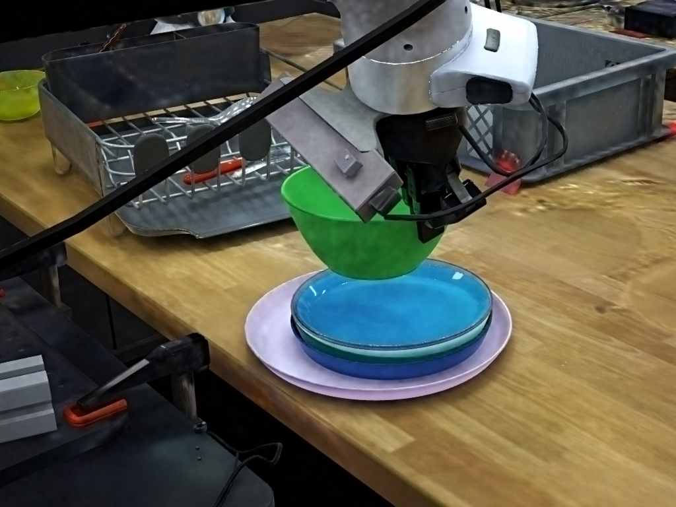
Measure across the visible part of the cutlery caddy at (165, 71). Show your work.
Actual size ~ 29.6 cm
Opposite edges: (48, 90), (259, 56)
Size in pixels = sqrt((259 - 48)**2 + (90 - 56)**2) = 214 px
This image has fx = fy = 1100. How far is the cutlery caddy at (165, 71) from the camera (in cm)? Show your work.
Distance = focal length * actual size / size in pixels = 1100 * 29.6 / 214 = 152.1 cm
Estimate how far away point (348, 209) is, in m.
1.02
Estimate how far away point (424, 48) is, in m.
0.70
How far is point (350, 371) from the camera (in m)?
0.95
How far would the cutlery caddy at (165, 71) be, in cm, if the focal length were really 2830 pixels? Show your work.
Distance = focal length * actual size / size in pixels = 2830 * 29.6 / 214 = 391.4 cm
